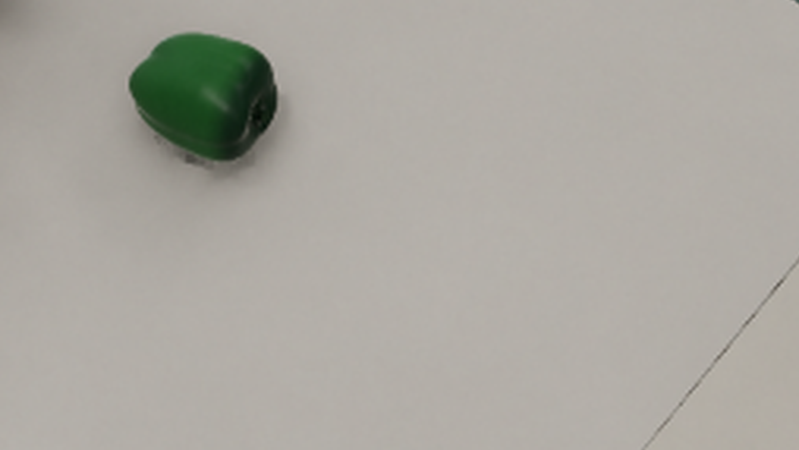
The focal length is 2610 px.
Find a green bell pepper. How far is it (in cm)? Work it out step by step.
Pixel: (234, 92)
Edge pixels: (141, 59), (270, 124)
Apparent size = √((270 - 141)² + (124 - 59)²) = 144 px
Real size ≈ 9.4 cm
Distance = focal length × real size / apparent size = 2610 × 9.4 / 144 = 170.4 cm
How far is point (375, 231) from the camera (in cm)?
170.4
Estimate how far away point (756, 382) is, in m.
1.646
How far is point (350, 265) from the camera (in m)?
1.693
